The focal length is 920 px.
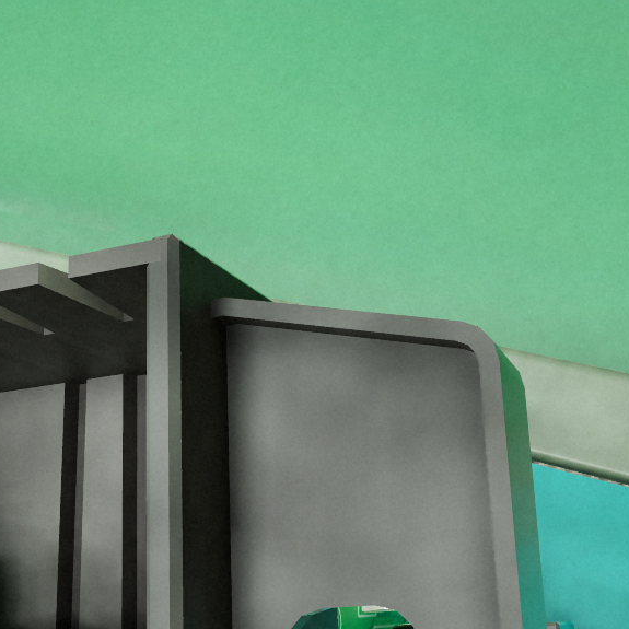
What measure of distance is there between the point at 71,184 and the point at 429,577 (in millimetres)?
303

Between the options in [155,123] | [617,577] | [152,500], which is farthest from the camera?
[155,123]

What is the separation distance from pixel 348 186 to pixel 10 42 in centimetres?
17.2

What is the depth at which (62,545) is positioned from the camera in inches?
4.58

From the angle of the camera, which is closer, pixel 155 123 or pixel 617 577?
pixel 617 577

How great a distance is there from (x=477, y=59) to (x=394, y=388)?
0.24 meters

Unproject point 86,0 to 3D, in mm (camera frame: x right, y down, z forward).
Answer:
(-88, -122, 381)

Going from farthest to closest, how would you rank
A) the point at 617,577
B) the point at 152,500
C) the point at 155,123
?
the point at 155,123, the point at 617,577, the point at 152,500

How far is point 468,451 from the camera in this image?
0.08 meters

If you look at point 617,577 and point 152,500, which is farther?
point 617,577

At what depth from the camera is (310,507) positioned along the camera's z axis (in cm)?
8.4

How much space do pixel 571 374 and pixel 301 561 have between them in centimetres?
17.8

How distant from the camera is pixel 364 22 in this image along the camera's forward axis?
1.059 ft

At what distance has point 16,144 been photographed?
1.223ft

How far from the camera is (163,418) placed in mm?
81

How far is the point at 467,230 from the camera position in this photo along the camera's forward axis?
0.928ft

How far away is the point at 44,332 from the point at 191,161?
237 millimetres

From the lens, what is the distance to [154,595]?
3.02 inches

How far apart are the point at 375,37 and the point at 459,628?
27.2cm

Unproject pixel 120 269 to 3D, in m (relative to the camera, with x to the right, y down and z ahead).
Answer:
(-0.018, -0.004, 0.087)

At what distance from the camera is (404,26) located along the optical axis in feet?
1.03

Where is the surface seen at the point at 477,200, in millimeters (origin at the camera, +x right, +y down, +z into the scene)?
(50, -35, 285)
